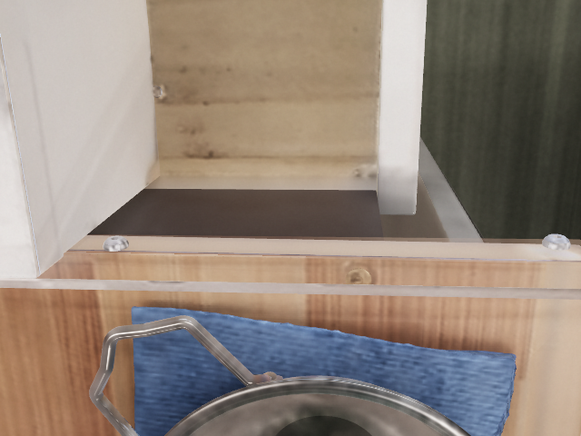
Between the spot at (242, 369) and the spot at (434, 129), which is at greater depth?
spot at (434, 129)
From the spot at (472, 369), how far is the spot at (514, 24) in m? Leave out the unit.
0.55
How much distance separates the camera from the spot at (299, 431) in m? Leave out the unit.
0.17
